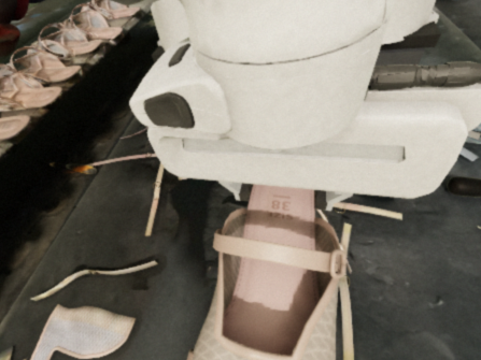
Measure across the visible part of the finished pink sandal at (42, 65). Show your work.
True span ≈ 13.6 cm
Edges: (14, 51), (68, 79)
Span in the image = √((68 − 14)² + (79 − 51)²) = 61 px
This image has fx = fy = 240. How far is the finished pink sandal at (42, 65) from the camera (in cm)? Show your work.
Distance from the camera = focal length × true span ÷ span in the image = 240 × 13.6 ÷ 61 = 53.5 cm
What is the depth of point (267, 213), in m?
0.22
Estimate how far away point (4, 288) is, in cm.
49.1
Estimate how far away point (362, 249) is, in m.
0.40
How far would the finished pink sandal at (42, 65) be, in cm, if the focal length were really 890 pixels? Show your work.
Distance from the camera = focal length × true span ÷ span in the image = 890 × 13.6 ÷ 61 = 198.4 cm
